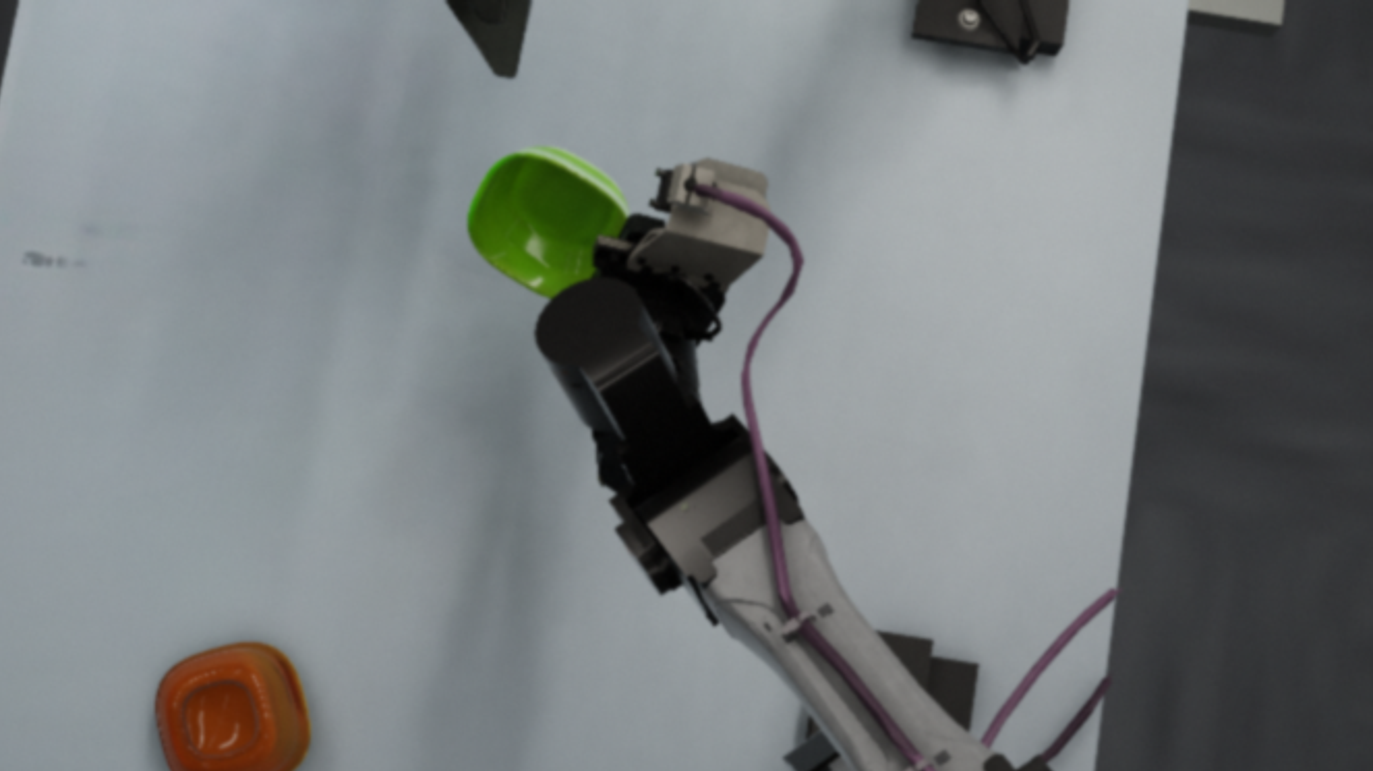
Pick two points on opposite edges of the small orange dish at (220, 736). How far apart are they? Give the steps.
Real size ≈ 9.4 cm
Opposite edges: (160, 739), (304, 698)
Size in the image = √((304 - 160)² + (739 - 698)²) = 150 px
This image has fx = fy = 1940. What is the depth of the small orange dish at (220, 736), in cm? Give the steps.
Distance = focal length · real size / size in the image = 1940 · 9.4 / 150 = 121.6 cm
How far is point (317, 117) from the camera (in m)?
1.350
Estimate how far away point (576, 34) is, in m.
1.365
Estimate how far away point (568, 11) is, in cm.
136.7
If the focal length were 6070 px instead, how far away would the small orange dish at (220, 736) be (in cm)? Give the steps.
Distance = focal length · real size / size in the image = 6070 · 9.4 / 150 = 380.4 cm
